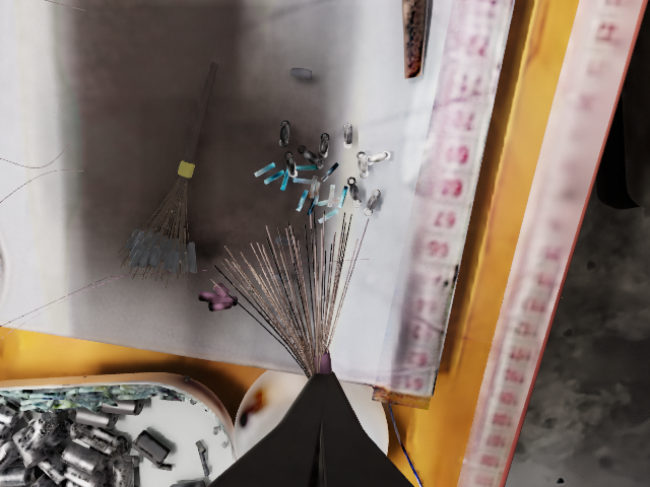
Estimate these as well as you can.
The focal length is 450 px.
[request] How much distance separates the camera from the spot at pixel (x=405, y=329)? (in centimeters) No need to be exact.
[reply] 15 centimeters
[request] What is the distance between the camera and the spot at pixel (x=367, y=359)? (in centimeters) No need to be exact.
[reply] 16 centimeters
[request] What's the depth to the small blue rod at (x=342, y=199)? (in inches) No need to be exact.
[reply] 5 inches
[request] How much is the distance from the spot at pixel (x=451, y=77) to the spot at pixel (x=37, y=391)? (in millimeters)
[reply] 206 millimeters
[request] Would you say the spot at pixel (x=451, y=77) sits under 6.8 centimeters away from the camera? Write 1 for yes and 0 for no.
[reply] 0
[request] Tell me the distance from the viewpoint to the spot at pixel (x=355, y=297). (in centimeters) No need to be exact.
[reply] 15 centimeters
